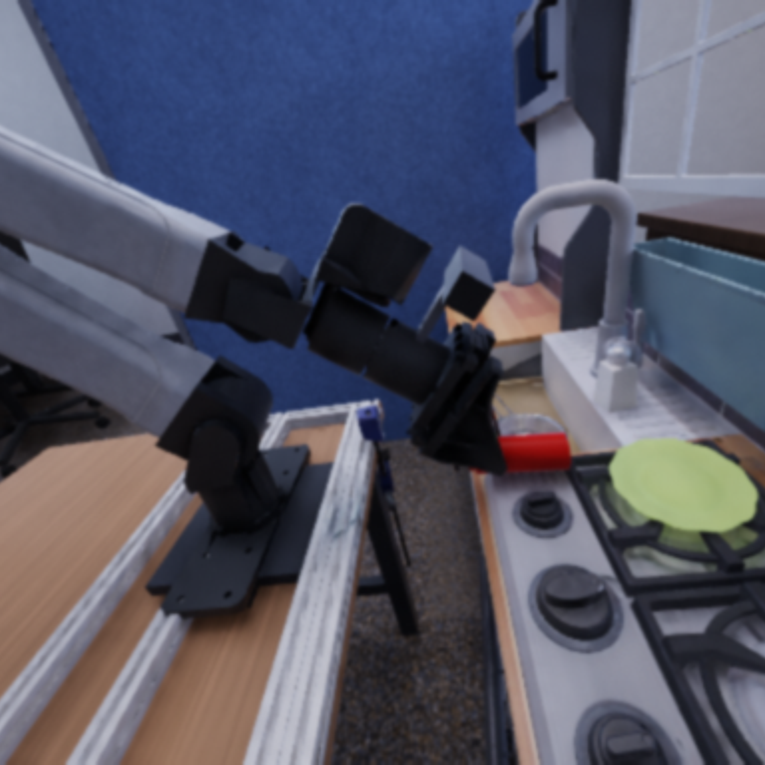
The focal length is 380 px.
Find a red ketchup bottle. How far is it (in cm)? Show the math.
Pixel: (524, 447)
Edges: (504, 454), (569, 450)
Size in pixels = √((569 - 504)² + (454 - 450)²) = 65 px
Physical size ≈ 5.7 cm
Distance from the camera = focal length × physical size / size in pixels = 380 × 5.7 / 65 = 33.3 cm
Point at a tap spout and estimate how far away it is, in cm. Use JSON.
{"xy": [522, 261], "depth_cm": 48.2}
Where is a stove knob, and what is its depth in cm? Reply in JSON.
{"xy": [578, 612], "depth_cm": 24.3}
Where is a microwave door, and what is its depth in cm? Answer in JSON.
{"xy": [550, 42], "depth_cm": 55.3}
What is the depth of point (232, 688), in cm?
26.1
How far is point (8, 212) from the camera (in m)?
0.226
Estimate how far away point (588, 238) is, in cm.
60.4
